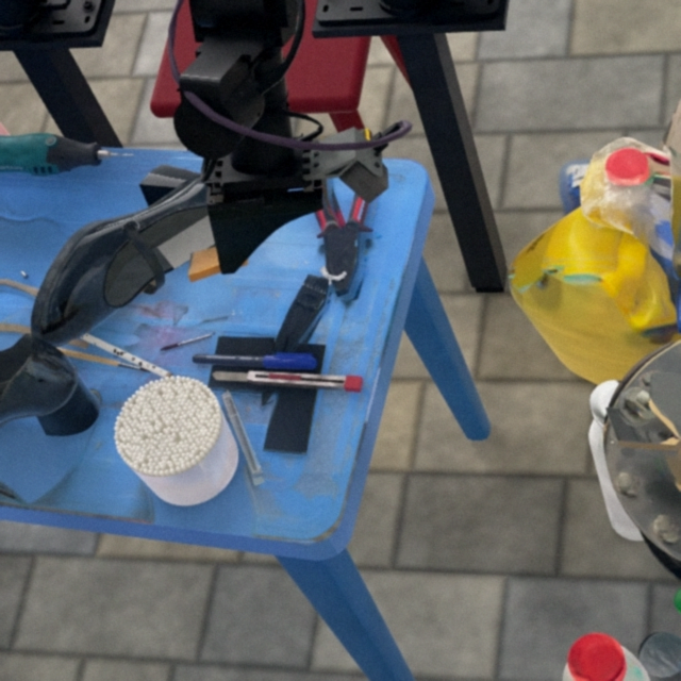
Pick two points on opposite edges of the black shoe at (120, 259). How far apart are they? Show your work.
Physical span ≈ 9.2 cm
Opposite edges: (90, 222), (148, 294)
Span in pixels = √((148 - 90)² + (294 - 222)²) = 92 px
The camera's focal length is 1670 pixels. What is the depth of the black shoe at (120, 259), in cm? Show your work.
Distance = focal length · physical span / span in pixels = 1670 · 9.2 / 92 = 167.0 cm
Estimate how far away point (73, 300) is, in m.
1.613
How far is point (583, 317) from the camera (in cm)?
192.7
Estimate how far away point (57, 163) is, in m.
1.773
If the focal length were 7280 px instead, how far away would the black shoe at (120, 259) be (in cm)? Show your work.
Distance = focal length · physical span / span in pixels = 7280 · 9.2 / 92 = 728.0 cm
